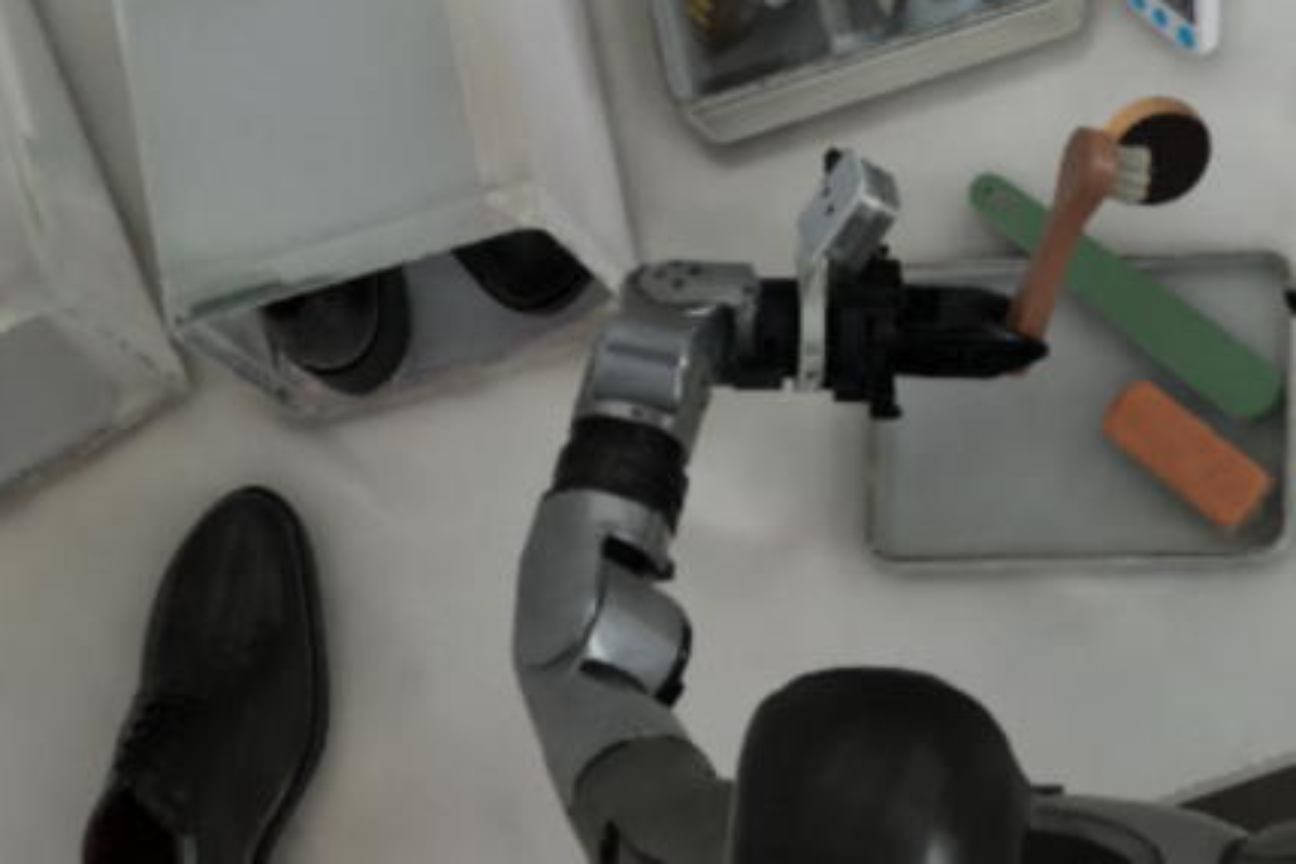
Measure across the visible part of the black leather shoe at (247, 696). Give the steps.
Physical size ~ 10.5 cm
Endpoints: (139, 665), (329, 721)
Apparent size = sqrt((329 - 139)**2 + (721 - 665)**2) = 198 px
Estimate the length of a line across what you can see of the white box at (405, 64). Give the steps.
Physical size ~ 26.1 cm
Endpoints: (133, 117), (588, 29)
Apparent size = sqrt((588 - 133)**2 + (117 - 29)**2) = 463 px
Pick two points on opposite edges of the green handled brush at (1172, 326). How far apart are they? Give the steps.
Physical size ~ 3.2 cm
Endpoints: (1151, 355), (1189, 304)
Apparent size = sqrt((1189 - 1151)**2 + (355 - 304)**2) = 64 px
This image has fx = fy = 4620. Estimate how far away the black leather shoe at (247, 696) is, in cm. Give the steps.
Depth = focal length * physical size / apparent size = 4620 * 10.5 / 198 = 245.0 cm
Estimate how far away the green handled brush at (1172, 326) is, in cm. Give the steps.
Depth = focal length * physical size / apparent size = 4620 * 3.2 / 64 = 231.0 cm
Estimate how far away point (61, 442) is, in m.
2.562
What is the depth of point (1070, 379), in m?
2.372
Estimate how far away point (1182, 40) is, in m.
2.384
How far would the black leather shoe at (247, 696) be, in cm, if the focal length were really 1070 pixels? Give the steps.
Depth = focal length * physical size / apparent size = 1070 * 10.5 / 198 = 56.7 cm
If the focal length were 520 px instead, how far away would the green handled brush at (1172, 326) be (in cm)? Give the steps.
Depth = focal length * physical size / apparent size = 520 * 3.2 / 64 = 26.0 cm
